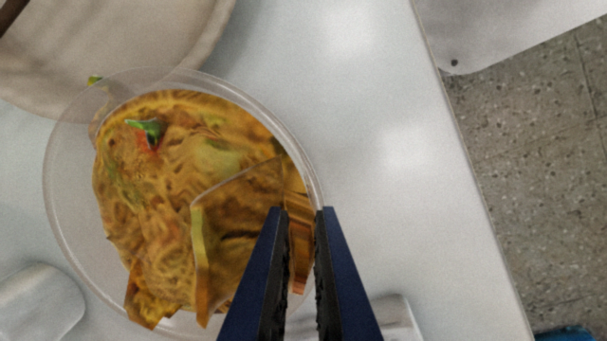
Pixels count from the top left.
> What's the range from the camera to the surface at <587, 0>? I need it in inches. Just the number.
18.8
> Give the 3D distance separating the surface at <3, 19> and the surface at <587, 0>. I need it in inches. Just the number.
29.1
> Which of the two, the surface at <244, 120> or the surface at <74, 91>, is further from the camera?
surface at <74, 91>
> From where this photo was taken, how far away is the surface at <3, 19>? I need it in inches. Just the number.
5.3
> How far would I have to move to get from the surface at <74, 91> to the surface at <244, 120> in a straight line? I need it in inches. Just the number.
4.9
> Distance, the surface at <121, 136> to the surface at <270, 138>? I need it in inches. Just the number.
2.4
> How far away from the viewer does the surface at <121, 136> sit? I need it in inches. Just the number.
4.6
